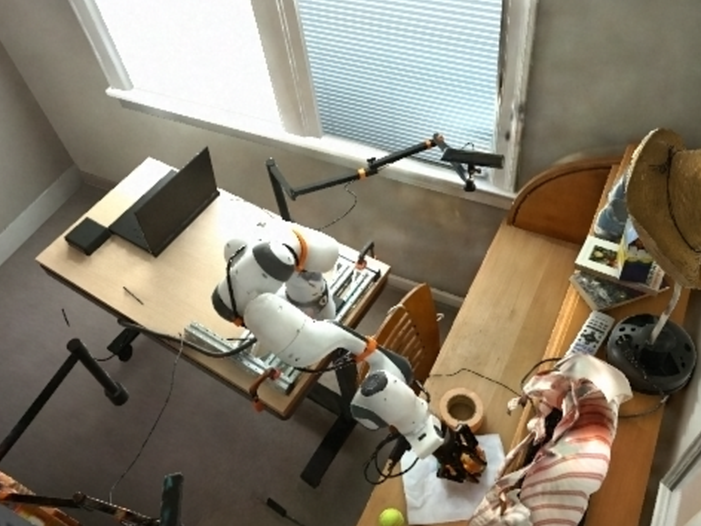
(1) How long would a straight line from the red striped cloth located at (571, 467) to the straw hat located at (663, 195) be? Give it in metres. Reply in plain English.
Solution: Somewhere around 0.51 m.
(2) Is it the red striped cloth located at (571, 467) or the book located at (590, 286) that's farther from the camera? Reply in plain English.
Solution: The book is farther.
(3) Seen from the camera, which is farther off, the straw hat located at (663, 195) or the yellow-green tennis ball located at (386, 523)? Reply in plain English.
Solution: The farther one is the yellow-green tennis ball.
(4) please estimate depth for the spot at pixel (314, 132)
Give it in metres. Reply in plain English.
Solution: It's 2.43 m away.
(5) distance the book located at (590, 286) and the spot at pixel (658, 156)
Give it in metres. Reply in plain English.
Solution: 0.38 m or so.
